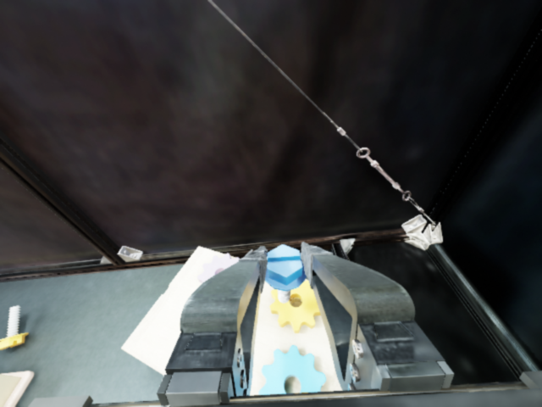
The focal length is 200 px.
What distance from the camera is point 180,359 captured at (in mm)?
60

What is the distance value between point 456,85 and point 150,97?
35.2 centimetres

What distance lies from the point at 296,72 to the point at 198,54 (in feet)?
0.337

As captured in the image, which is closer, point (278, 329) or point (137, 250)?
point (278, 329)

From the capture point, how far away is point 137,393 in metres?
0.270

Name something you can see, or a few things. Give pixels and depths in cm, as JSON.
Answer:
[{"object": "yellow headed bolt", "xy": [13, 316], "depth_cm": 33.1}, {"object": "blue gear", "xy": [307, 375], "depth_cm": 16.1}]

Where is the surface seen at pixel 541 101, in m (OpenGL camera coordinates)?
(0.285, 0.107, -0.213)

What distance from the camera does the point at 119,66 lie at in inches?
8.19

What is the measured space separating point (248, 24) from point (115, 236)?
1.335 feet

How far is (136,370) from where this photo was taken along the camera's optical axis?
0.288m

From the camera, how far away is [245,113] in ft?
0.802

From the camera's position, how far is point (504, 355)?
0.255 m

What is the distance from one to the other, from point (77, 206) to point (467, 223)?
2.010ft

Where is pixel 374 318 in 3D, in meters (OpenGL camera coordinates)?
(0.035, -0.039, -0.068)

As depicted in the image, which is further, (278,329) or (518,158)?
(518,158)

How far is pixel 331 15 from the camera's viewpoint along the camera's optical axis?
190 millimetres

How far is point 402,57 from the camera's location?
0.702 ft

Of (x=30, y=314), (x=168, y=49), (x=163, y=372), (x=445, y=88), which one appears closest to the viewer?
(x=163, y=372)
